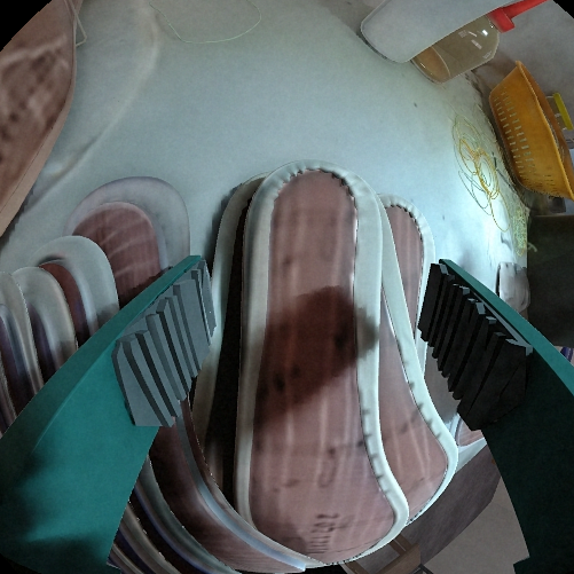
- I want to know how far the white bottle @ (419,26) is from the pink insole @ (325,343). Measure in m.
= 0.239
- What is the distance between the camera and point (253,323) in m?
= 0.097
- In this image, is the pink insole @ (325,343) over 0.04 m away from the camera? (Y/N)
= Y
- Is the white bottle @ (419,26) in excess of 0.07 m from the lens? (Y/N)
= Y
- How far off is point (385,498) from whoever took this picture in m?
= 0.082
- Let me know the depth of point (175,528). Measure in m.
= 0.067
